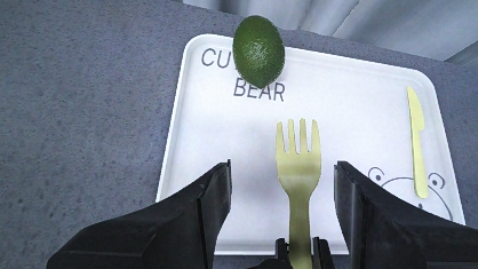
Which way and how far, on each of its three axes, should the hand travel to reach the dark green fruit? I need it in m.
0.04 left; 0.05 up; 0.18 forward

how far up or down should you move the gripper, in its own frame, to line up on point <327, 40>? I need it in m.
0.06 up

How far forward, along the gripper's axis, is the light yellow knife from the tips of the jaws? I need it in m. Leave out the unit.
0.21

How far left or right of the fingertips is the light yellow knife? I need it in m.
0.18 right

left or right to line up w/ point <316, 160>?
right

Which of point <74, 139> and the light yellow fork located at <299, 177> sits nearer to my fingertips?
light yellow fork

Along the approach vector, what's the offset from the TCP to point <327, 40>? I need it in m. Leave out the unit.
0.30

